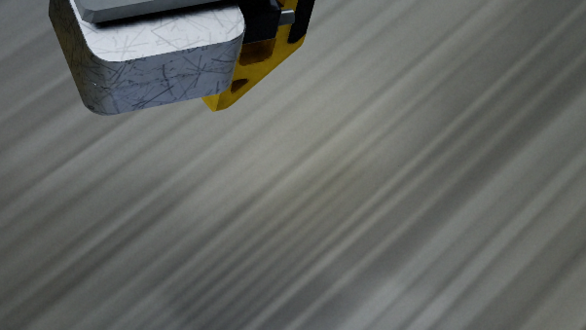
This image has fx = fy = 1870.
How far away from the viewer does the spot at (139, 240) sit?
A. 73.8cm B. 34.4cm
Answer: A
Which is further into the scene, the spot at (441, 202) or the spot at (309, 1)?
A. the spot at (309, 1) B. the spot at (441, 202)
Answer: B
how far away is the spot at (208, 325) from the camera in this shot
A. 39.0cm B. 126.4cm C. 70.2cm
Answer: C
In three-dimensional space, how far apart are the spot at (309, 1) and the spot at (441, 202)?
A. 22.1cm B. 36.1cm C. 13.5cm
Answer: A
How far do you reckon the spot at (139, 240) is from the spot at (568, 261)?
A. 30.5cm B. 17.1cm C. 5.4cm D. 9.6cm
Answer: B
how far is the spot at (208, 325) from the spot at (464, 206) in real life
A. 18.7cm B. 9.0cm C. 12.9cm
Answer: C
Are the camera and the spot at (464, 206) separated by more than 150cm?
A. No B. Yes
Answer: A
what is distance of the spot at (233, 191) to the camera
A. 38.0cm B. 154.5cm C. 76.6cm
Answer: C
